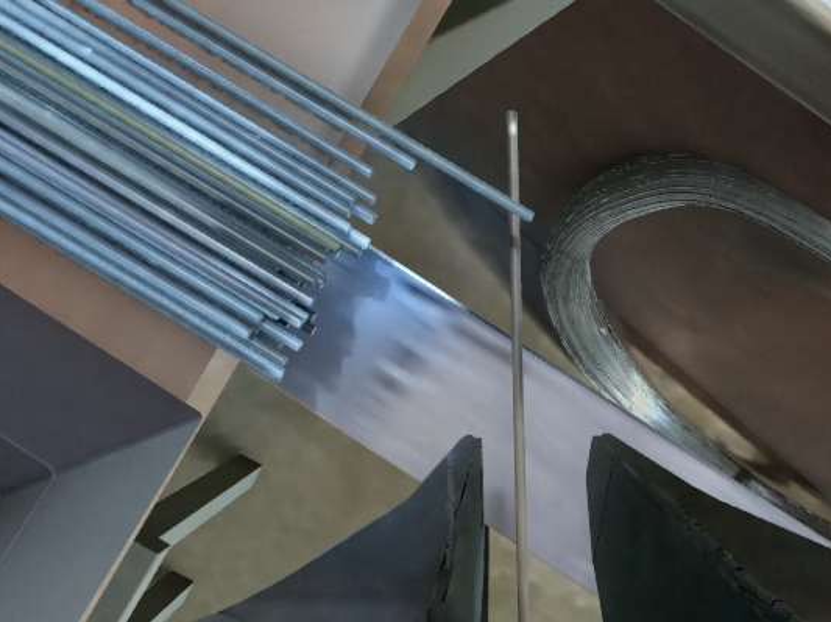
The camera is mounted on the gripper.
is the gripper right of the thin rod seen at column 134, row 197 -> yes
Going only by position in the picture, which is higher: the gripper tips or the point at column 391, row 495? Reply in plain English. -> The gripper tips are higher in the picture.
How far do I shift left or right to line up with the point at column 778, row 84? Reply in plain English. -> The left/right gap between the gripper fingers and the point at column 778, row 84 measures 4.3 centimetres right.
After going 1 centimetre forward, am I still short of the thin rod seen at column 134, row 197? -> yes
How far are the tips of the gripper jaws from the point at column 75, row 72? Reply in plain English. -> The separation between the fingertips and the point at column 75, row 72 measures 10.0 centimetres.
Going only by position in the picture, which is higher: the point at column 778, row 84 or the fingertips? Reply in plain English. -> The point at column 778, row 84 is higher in the picture.
